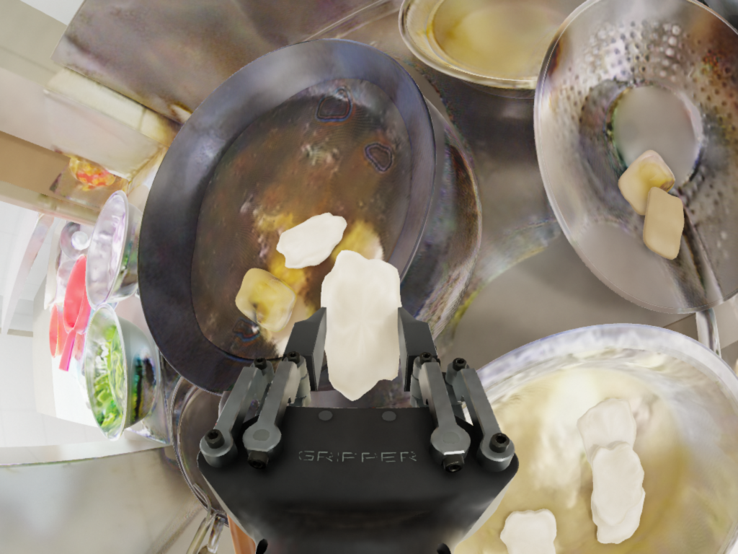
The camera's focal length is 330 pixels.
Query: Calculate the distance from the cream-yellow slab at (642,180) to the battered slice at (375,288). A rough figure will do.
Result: roughly 0.33 m
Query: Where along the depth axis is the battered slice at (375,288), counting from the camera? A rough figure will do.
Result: The depth is 0.18 m.
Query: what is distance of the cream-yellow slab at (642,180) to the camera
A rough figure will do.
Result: Estimated at 0.27 m.
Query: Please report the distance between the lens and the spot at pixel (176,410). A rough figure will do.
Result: Looks like 0.41 m.
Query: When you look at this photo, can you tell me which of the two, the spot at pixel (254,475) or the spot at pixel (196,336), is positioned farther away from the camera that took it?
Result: The spot at pixel (196,336) is more distant.
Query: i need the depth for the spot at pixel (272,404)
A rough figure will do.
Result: Close to 0.09 m.
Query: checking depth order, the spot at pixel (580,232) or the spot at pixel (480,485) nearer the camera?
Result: Closer: the spot at pixel (480,485)
